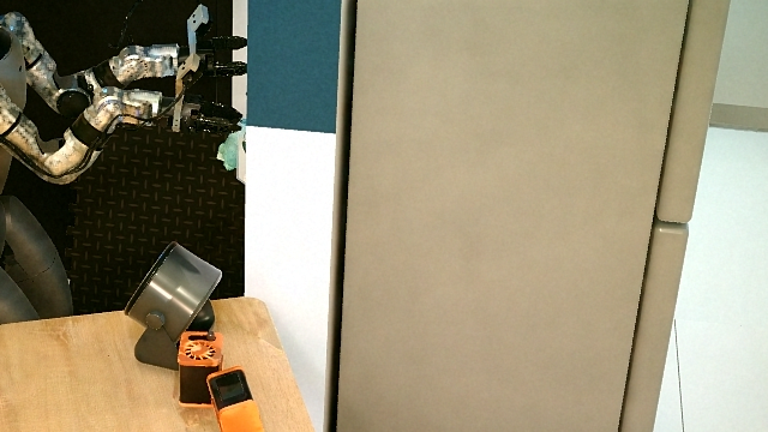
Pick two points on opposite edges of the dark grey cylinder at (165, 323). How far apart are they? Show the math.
Physical span: about 19.7 cm
Opposite edges: (139, 362), (206, 262)
Apparent span = sqrt((206 - 139)^2 + (362 - 262)^2) = 120 px
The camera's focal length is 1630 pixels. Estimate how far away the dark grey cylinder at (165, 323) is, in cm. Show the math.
Distance = focal length * physical span / apparent span = 1630 * 19.7 / 120 = 267.6 cm
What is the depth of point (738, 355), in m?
4.070
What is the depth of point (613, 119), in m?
2.638
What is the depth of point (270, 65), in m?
2.604
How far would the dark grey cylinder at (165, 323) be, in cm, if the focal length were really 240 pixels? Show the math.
Distance = focal length * physical span / apparent span = 240 * 19.7 / 120 = 39.4 cm
